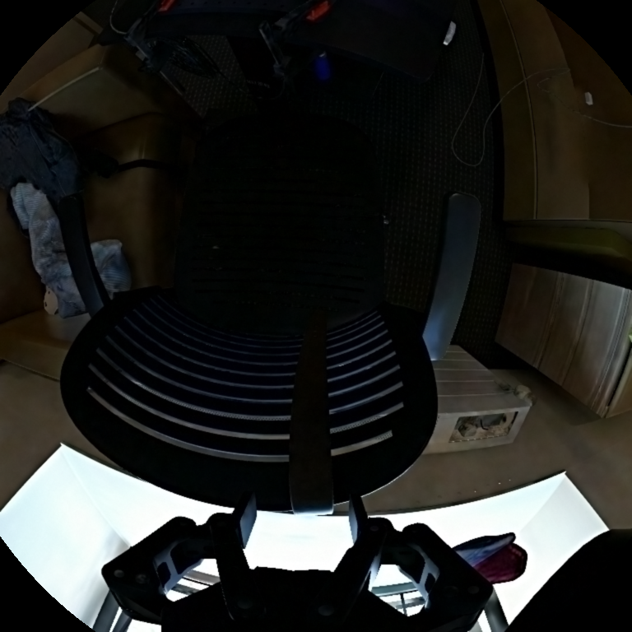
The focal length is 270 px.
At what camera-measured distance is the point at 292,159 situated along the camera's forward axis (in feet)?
1.62

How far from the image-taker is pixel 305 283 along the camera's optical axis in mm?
619

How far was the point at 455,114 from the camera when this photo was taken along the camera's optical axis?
77.3cm

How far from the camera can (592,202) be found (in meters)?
0.38

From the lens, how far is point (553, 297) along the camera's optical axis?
0.68 m

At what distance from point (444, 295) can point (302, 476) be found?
0.869 ft

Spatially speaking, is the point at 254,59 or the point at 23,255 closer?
the point at 254,59

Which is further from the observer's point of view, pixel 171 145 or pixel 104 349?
pixel 171 145

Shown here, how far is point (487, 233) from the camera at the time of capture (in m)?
0.91

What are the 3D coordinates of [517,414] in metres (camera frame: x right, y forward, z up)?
(0.508, 0.503, -0.249)

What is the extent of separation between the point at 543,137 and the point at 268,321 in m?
1.07

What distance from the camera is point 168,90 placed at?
18.71 inches

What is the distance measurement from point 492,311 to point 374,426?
3.464 ft

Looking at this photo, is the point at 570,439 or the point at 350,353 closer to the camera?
the point at 350,353

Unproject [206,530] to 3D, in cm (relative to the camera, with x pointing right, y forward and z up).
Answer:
(-5.4, 9.3, -10.6)

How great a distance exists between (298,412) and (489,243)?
42.51 inches

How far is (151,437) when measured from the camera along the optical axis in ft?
0.76
